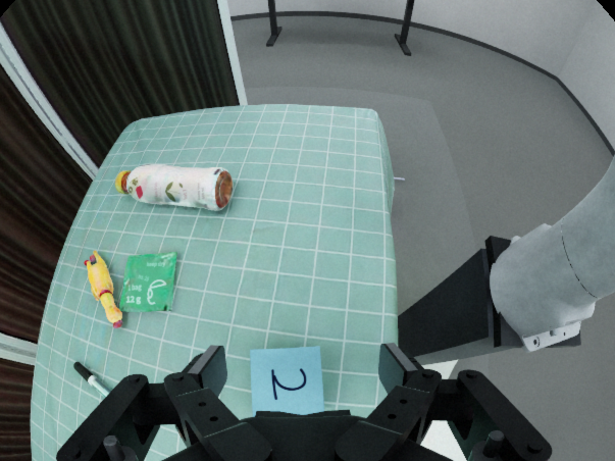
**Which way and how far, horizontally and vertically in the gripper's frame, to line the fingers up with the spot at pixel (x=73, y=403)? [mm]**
To center the spot at pixel (x=73, y=403) on the tool axis, the gripper moves 360 mm left and 174 mm down.

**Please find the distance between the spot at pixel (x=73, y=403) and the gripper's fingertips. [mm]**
From the end effector fingertips to the spot at pixel (x=73, y=403) it is 417 mm.

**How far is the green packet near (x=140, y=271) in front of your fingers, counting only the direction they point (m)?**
In the gripper's forward direction, the gap from the tips to the green packet near (x=140, y=271) measures 0.212 m.

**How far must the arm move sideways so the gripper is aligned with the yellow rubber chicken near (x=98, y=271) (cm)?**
Measured left/right from the fingertips, the yellow rubber chicken near (x=98, y=271) sits 30.5 cm left.

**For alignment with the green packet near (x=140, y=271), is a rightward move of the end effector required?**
no

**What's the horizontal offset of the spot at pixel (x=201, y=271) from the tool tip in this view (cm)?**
The side offset from the fingertips to the spot at pixel (x=201, y=271) works out to 14.0 cm left.

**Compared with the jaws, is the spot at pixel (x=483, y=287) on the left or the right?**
To center on the spot at pixel (x=483, y=287), the arm must translate right.

